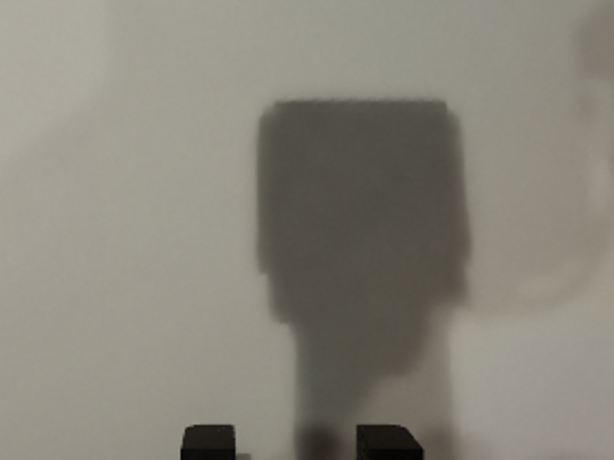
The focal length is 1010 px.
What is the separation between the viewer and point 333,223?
23.4cm

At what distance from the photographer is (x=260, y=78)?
0.254 meters

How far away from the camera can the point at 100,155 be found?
0.786 feet

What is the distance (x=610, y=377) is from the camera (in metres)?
0.220

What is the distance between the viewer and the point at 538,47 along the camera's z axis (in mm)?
264

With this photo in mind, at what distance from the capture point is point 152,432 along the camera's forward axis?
0.206 meters

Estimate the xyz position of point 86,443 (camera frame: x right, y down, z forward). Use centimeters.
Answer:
(-4.6, 4.4, 20.4)

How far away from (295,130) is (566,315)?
76 millimetres

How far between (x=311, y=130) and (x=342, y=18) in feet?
0.119

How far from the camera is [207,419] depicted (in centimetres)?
20.9

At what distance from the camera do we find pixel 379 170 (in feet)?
0.795

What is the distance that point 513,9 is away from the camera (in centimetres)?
27.0

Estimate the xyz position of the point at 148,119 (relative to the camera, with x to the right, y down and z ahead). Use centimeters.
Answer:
(-3.9, -2.7, 24.5)

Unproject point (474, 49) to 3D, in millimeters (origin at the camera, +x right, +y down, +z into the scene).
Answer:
(42, -45, 262)
